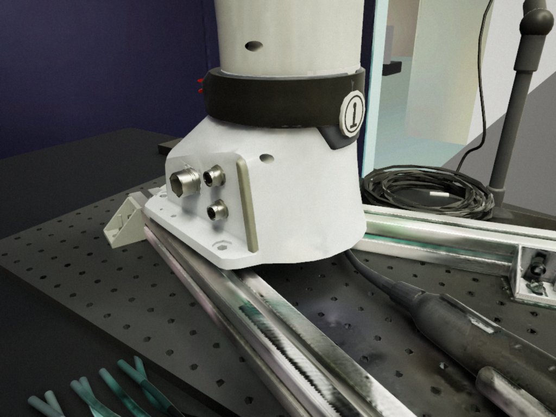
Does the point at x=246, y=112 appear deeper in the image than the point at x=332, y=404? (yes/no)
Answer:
Yes
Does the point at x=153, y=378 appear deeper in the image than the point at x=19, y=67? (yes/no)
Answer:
No
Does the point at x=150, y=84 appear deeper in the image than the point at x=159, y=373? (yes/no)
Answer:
Yes
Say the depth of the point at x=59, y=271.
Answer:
Close to 40.2 cm.
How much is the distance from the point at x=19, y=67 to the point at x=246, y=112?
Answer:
That's roughly 93.9 cm.
